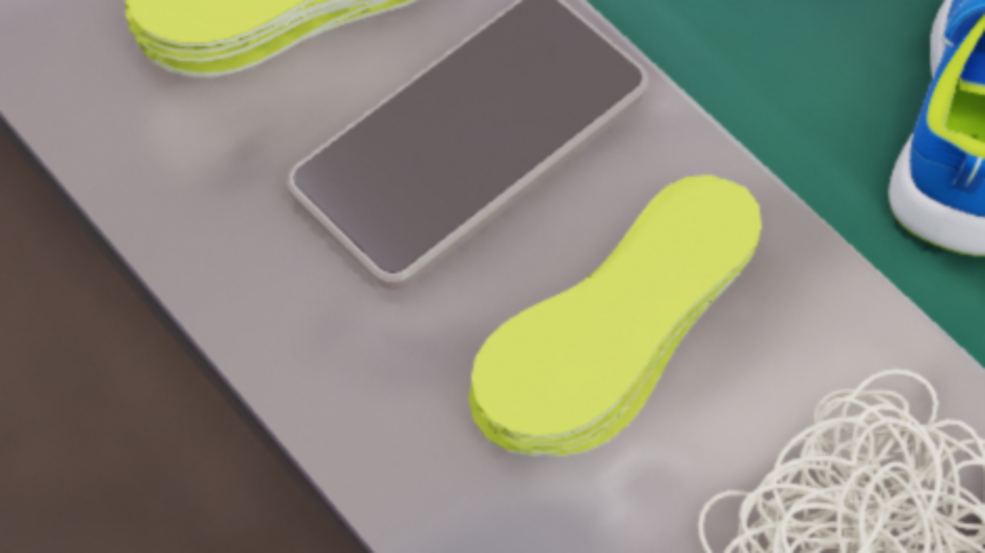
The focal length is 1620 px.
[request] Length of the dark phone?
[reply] approximately 6.3 in
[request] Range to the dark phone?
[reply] approximately 27.9 in
